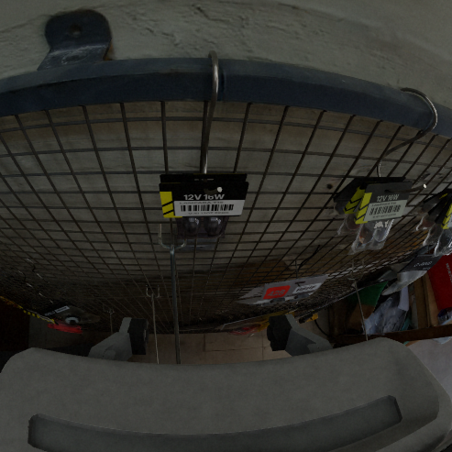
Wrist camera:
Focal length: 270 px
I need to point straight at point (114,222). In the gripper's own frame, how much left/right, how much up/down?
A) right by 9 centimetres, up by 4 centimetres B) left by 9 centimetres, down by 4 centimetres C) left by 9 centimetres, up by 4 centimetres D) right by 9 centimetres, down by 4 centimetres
C
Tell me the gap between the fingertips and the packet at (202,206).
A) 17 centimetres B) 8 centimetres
B
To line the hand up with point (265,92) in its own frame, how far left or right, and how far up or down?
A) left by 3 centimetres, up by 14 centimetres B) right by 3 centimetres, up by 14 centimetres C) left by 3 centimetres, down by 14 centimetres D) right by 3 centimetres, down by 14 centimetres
B
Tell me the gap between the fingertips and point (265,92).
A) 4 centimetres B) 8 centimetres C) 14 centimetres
C
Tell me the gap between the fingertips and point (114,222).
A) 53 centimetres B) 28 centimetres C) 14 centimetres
C
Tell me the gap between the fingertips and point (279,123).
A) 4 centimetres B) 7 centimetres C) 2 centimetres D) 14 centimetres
D
